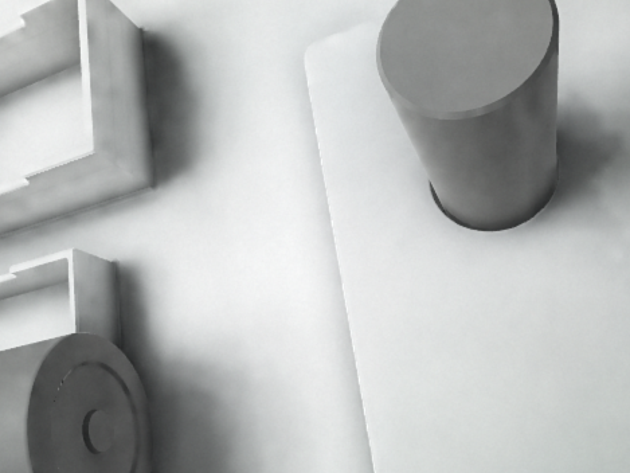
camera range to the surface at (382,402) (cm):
9.1
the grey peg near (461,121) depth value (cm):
6.1
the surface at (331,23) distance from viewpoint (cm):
12.6
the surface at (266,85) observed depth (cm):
12.7
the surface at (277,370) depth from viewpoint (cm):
11.1
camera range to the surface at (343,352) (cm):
10.8
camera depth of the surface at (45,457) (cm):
8.7
